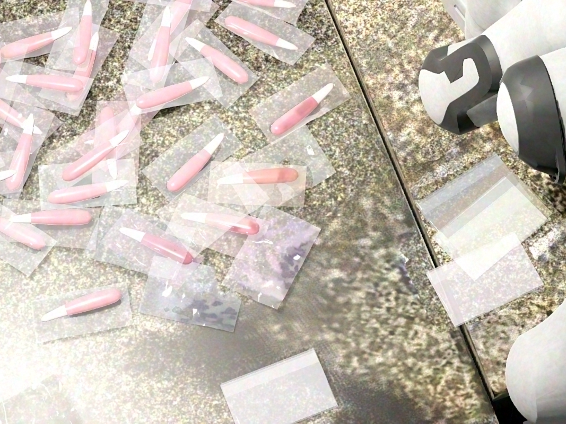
distance from camera to the spot at pixel (122, 362)? [feet]
8.9
Is distance camera to the bag near (222, 201) smaller than 20 feet?
yes
I'd like the distance from the camera to the spot at pixel (421, 149). [feet]
9.1
What's the camera's distance to the spot at pixel (45, 359)? [feet]
8.9
What's the distance from my viewpoint to the spot at pixel (158, 129)? [feet]
9.2
What's the depth of the spot at pixel (519, 308) in this frame? [feet]
8.9
Tell me how far it is between the bag near (222, 201) and the spot at pixel (122, 362). [feet]
0.8
Guess how far the spot at pixel (165, 345) is from the lens. [feet]
8.9
